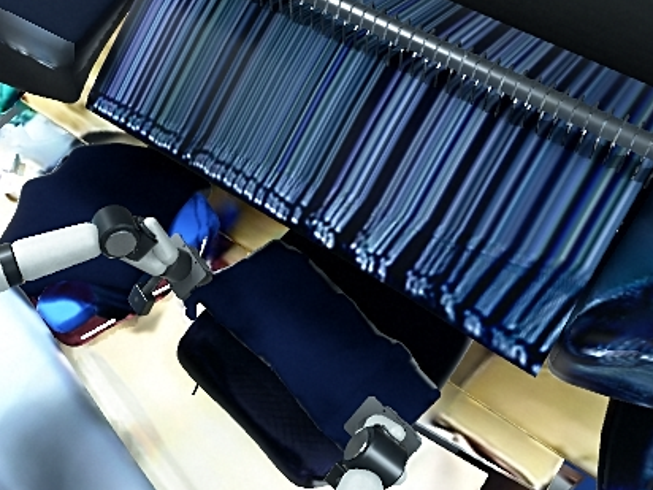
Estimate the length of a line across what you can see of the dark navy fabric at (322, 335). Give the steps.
True size ≈ 19.0 cm
Edges: (283, 381), (353, 300)
Size in the image = √((353 − 283)² + (381 − 300)²) = 107 px
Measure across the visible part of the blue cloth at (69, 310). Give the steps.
True size ≈ 9.6 cm
Edges: (58, 282), (76, 328)
Size in the image = √((76 − 58)² + (328 − 282)²) = 49 px
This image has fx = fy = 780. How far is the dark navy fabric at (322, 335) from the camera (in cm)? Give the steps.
Depth = focal length × true size ÷ size in the image = 780 × 19.0 ÷ 107 = 138.5 cm
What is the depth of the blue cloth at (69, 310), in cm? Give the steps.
Depth = focal length × true size ÷ size in the image = 780 × 9.6 ÷ 49 = 152.8 cm
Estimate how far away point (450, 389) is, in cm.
138.6
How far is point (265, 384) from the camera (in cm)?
133.8
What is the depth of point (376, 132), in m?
0.92
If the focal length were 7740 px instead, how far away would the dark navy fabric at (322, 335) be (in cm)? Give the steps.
Depth = focal length × true size ÷ size in the image = 7740 × 19.0 ÷ 107 = 1374.4 cm
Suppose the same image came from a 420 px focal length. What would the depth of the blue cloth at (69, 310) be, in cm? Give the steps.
Depth = focal length × true size ÷ size in the image = 420 × 9.6 ÷ 49 = 82.3 cm
